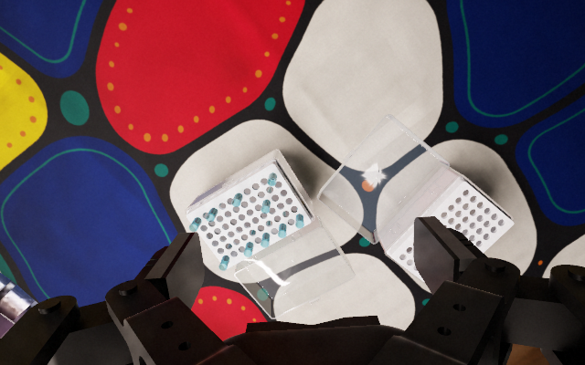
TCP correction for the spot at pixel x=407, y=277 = 14.2 cm right; 18.7 cm down
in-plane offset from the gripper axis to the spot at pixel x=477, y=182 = 21.3 cm right; 5.6 cm down
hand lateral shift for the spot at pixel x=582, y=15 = 29.4 cm right
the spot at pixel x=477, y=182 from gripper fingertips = 35.7 cm
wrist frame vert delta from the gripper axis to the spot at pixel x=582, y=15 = 12.8 cm up
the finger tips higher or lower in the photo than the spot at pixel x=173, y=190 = lower
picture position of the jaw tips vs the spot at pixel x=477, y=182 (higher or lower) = lower
